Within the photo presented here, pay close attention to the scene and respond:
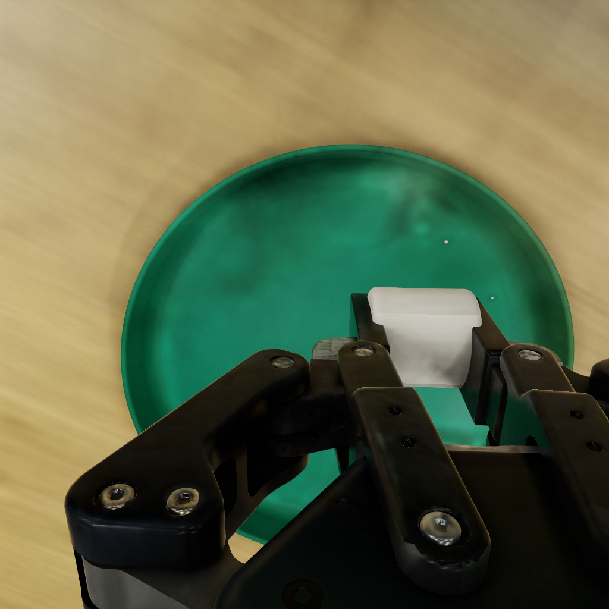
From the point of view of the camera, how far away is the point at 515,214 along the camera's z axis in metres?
0.207

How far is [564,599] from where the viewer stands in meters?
0.070

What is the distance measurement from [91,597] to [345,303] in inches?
6.61

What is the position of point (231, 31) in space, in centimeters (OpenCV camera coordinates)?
(-2.7, -10.2, 20.9)

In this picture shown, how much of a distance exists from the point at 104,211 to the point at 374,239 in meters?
0.112

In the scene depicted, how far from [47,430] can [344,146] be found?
191mm

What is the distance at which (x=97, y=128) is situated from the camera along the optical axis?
0.725 feet

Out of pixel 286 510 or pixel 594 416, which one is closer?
pixel 594 416

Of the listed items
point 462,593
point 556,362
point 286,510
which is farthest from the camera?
point 286,510

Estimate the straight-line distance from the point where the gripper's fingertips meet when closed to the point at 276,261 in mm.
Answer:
80

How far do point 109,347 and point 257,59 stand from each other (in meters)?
0.138

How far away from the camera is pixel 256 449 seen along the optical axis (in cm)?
12.2

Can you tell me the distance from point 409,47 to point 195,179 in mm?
97

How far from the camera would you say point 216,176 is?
22.6 cm

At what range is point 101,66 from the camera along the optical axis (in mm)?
214

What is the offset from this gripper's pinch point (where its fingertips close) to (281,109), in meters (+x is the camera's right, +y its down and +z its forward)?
(-0.042, -0.082, 0.045)

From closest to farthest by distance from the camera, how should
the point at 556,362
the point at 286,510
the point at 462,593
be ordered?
the point at 462,593 < the point at 556,362 < the point at 286,510

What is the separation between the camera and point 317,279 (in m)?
0.236

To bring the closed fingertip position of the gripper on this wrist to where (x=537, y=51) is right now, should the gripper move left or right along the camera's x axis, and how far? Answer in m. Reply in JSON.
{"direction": "right", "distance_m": 0.054}

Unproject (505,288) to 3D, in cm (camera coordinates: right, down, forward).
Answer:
(8.5, -0.7, 23.6)

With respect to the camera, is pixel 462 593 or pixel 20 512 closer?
pixel 462 593

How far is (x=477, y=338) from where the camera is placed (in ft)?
0.464

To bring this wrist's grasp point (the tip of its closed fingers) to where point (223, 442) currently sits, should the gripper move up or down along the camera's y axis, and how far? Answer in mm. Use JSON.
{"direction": "down", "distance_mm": 18}

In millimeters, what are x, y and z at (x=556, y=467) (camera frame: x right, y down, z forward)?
(39, 25, 87)

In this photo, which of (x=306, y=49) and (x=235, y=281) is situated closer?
(x=306, y=49)

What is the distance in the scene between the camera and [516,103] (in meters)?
0.215
